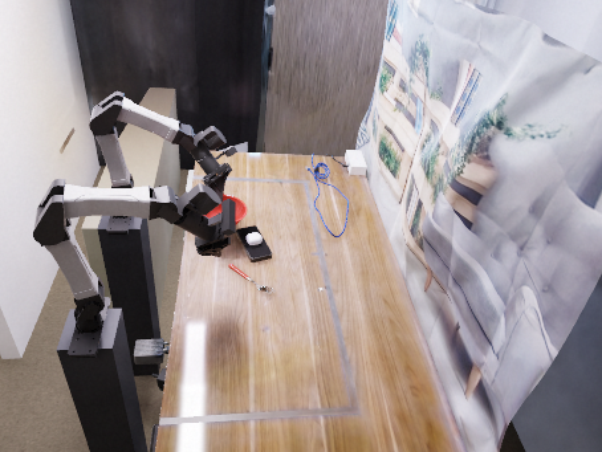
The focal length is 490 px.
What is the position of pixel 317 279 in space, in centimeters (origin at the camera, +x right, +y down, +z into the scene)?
(5.5, 17.4, 160.2)

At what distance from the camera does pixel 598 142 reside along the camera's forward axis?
2.561 ft

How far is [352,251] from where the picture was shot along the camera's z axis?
1727 millimetres

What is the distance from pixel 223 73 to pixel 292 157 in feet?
4.021

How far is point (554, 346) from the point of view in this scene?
875mm

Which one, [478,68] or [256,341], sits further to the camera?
[256,341]

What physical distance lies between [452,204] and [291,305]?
58.8 centimetres

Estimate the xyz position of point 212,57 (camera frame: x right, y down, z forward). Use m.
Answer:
(-0.552, -1.055, 3.040)

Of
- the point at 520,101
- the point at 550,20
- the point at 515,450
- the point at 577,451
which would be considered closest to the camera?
the point at 520,101

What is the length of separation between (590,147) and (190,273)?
1.168 m

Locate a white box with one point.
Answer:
[353,159]

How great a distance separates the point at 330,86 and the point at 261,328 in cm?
226.1

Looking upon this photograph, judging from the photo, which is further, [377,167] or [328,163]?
[328,163]

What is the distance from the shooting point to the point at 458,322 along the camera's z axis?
4.233 feet

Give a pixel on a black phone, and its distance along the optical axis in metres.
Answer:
(264, 251), 1.653 metres

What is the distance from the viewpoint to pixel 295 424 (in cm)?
120.5

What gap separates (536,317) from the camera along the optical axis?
0.933m

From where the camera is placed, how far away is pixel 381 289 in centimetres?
159.4

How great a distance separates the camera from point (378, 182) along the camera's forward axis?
6.476ft
